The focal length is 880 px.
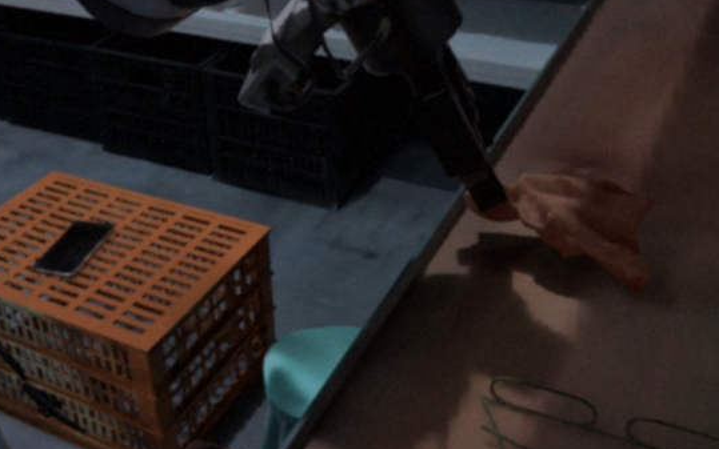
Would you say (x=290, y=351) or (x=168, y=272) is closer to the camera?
(x=290, y=351)

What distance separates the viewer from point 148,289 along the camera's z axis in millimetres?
1288

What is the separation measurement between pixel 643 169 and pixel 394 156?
1.348m

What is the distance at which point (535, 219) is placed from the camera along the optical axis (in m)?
0.691

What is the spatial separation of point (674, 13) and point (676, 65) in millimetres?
188

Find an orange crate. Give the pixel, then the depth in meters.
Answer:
(151, 356), 1.188 meters

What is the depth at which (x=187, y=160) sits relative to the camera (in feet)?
7.019

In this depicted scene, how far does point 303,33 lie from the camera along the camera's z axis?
1.886 feet

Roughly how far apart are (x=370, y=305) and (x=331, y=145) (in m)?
0.390

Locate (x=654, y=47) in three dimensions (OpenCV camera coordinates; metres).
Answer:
(0.374, -0.226, 1.143)

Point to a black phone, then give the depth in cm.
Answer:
(72, 249), 135.8 cm

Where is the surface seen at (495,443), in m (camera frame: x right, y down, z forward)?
(0.088, 0.142, 0.578)

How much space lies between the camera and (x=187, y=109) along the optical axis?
2057 mm

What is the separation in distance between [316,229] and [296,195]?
5.25 inches

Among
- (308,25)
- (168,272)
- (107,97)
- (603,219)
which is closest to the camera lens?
(308,25)

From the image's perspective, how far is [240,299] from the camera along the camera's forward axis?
1408mm

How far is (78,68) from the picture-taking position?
85.26 inches

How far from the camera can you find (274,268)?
1.806m

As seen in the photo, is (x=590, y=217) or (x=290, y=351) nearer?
(x=590, y=217)
